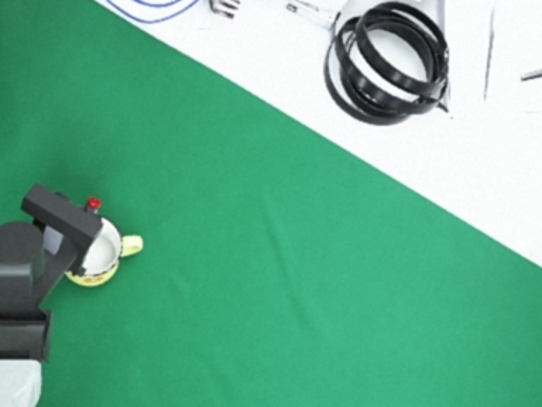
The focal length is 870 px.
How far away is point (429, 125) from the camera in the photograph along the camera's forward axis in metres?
1.572

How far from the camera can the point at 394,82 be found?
1504mm

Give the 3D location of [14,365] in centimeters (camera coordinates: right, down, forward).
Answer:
(-26.7, 16.8, 91.3)

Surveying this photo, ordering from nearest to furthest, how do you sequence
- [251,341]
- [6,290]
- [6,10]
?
[6,290]
[251,341]
[6,10]

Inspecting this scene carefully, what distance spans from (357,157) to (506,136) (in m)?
0.304

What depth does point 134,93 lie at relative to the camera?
4.786 ft

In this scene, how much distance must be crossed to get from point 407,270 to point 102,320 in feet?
1.656

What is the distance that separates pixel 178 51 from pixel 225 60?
86 mm

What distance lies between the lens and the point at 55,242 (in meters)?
1.005

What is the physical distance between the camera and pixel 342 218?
57.43 inches

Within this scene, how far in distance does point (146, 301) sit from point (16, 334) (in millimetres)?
418

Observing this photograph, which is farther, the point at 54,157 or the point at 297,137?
the point at 297,137

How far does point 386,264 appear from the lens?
1.448m

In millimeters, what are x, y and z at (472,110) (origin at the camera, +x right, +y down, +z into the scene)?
(371, -171, 1589)

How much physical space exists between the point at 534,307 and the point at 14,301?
35.33 inches

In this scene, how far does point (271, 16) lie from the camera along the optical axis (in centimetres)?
158.0

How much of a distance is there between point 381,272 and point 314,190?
0.584 ft

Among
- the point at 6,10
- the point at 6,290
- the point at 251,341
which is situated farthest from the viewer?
the point at 6,10

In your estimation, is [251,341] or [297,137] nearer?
[251,341]

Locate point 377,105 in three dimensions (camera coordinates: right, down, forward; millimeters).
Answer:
(190, -175, 1536)

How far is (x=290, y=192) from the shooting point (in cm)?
145.5

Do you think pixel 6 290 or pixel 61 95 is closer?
pixel 6 290

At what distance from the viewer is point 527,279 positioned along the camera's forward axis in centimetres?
148.5
